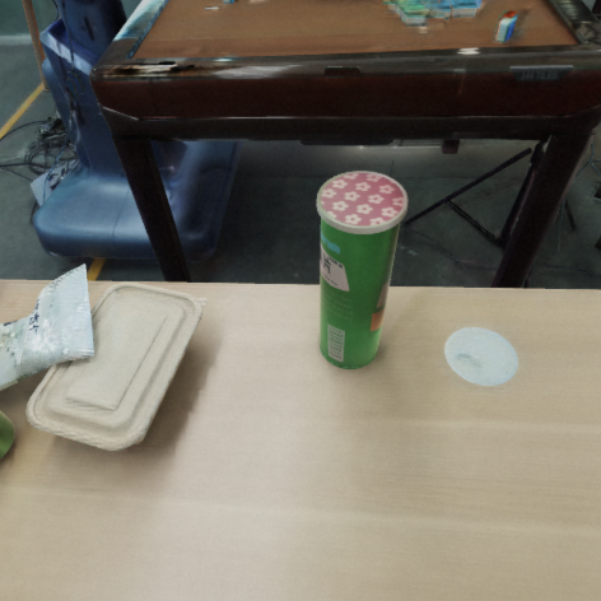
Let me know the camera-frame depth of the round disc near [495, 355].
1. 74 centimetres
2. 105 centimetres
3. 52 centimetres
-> 3.
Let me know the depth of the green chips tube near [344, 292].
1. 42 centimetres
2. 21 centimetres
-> 1.
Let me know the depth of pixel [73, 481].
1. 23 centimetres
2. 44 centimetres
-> 2.
